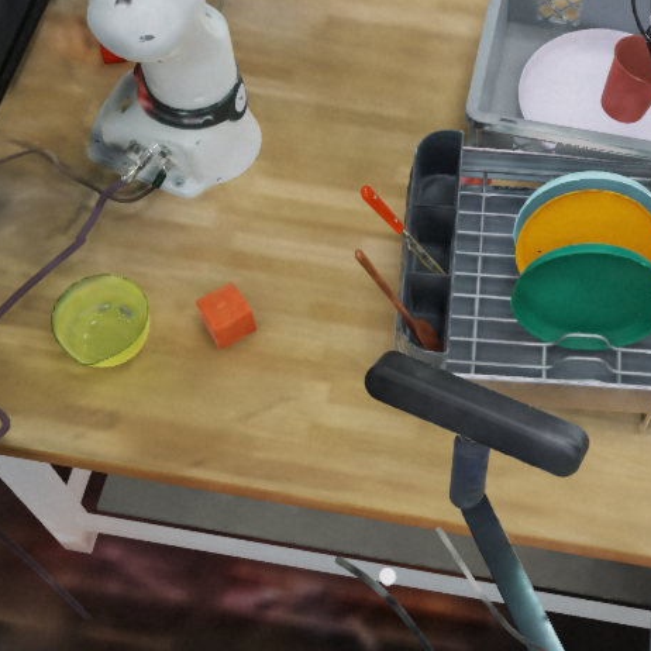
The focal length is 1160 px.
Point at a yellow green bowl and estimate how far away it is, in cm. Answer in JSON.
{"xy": [93, 323], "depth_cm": 143.2}
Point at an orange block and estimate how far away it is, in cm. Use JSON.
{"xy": [226, 327], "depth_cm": 139.0}
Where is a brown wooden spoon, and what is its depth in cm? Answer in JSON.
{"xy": [424, 330], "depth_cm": 136.0}
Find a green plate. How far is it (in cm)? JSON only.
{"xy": [554, 298], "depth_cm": 136.0}
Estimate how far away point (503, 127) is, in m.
1.49
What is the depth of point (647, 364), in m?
1.42
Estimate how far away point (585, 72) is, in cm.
165.9
